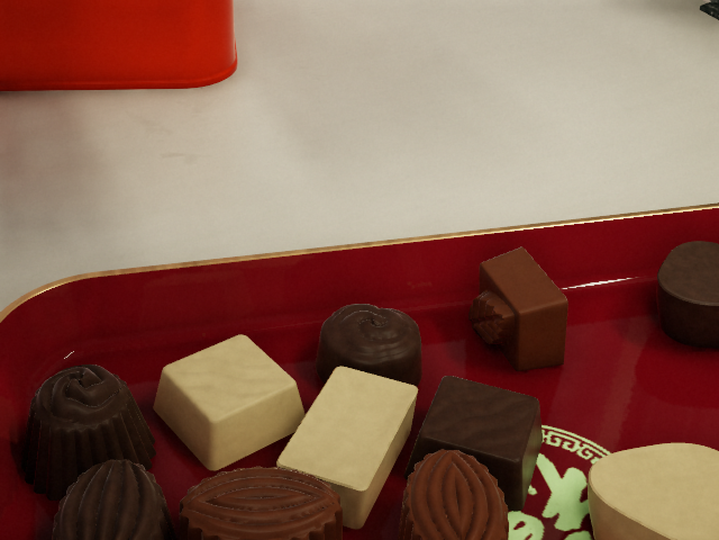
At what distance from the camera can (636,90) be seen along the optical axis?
0.439 metres

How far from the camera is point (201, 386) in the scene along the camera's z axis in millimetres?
255

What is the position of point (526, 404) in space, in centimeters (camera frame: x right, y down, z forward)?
(3.9, 3.2, 25.4)

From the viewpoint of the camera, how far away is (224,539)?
8.40 inches

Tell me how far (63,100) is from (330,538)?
248 millimetres

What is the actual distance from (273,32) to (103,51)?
88 mm

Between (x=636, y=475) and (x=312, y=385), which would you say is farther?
(x=312, y=385)

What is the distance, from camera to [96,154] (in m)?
0.377

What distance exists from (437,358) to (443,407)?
0.121ft

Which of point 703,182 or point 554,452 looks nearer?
point 554,452

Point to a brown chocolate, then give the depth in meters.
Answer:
(530,307), 0.273 meters

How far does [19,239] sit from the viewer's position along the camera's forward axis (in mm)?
333

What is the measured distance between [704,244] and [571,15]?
22.5 cm

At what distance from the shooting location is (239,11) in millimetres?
489

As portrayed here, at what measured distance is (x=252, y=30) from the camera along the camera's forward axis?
472 millimetres

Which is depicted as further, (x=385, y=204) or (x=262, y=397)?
(x=385, y=204)

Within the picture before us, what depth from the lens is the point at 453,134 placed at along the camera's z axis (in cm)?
40.1

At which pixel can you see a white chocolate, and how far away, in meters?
(335, 450), 0.240 meters

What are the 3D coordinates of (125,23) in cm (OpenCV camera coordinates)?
(-8.8, -9.3, 40.5)
